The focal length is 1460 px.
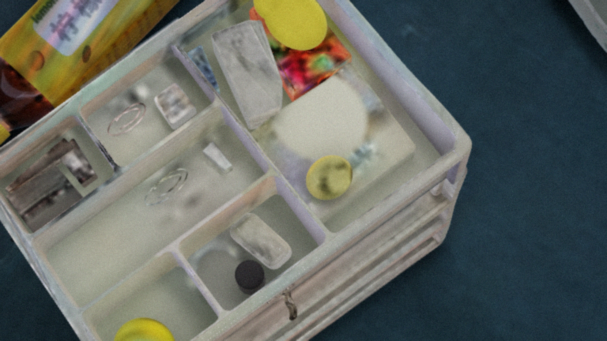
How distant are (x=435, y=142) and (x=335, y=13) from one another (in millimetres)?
87

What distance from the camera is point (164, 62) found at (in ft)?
2.576

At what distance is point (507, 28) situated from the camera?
3.213 feet

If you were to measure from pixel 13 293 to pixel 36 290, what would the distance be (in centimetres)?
1.5

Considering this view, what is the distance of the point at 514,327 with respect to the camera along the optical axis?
3.072 feet

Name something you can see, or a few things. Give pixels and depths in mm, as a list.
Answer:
- translucent rounded rectangular block (244, 230): 742 mm
- small whitish block (178, 107): 765 mm

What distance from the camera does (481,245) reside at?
948 mm

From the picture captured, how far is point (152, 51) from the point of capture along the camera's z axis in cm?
76.7

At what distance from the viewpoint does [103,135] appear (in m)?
0.775

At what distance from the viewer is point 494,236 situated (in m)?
0.949

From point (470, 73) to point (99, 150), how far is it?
11.89 inches

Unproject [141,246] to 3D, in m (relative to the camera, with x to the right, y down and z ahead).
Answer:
(-0.085, 0.040, 0.763)

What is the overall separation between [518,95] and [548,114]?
0.023 meters

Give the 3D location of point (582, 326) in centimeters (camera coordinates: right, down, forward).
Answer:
(17.9, 10.0, 93.6)

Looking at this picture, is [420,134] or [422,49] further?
[422,49]

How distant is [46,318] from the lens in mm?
939

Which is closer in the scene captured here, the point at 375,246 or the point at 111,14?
the point at 375,246

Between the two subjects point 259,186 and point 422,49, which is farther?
point 422,49
